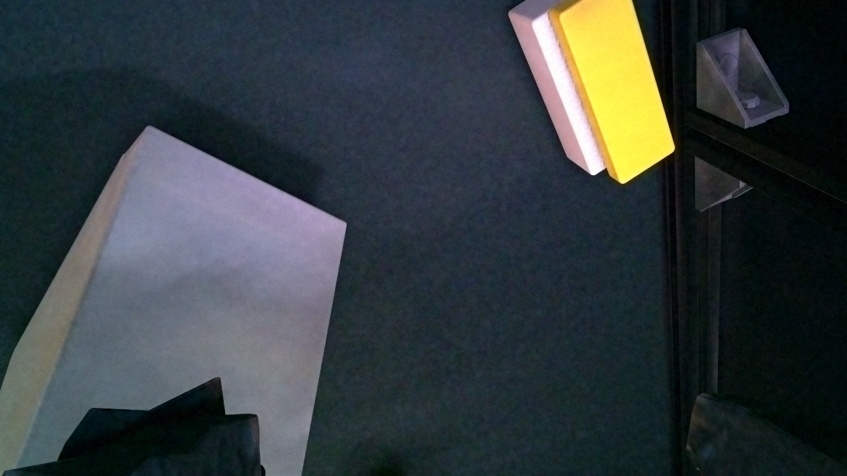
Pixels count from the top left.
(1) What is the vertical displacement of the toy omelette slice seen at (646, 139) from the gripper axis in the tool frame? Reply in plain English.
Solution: Looking through the wrist camera, the vertical separation between the gripper's forward line and the toy omelette slice seen at (646, 139) is 1.8 cm up.
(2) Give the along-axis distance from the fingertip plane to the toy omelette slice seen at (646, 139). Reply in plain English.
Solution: Only counting the approach direction, the toy omelette slice seen at (646, 139) is forward of the fingertip plane by 17.6 cm.
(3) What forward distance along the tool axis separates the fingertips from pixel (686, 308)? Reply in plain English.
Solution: Counting only the direction the gripper points, pixel (686, 308) is ahead of the jaw tips by 23.0 cm.
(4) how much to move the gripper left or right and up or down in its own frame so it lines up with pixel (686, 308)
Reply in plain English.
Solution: To line the gripper up with pixel (686, 308) in its own frame, it should move 12.6 cm to the right and 7.2 cm down.
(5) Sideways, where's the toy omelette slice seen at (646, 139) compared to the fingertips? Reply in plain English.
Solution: The left-right offset of the toy omelette slice seen at (646, 139) with respect to the end effector is 7.9 cm to the right.
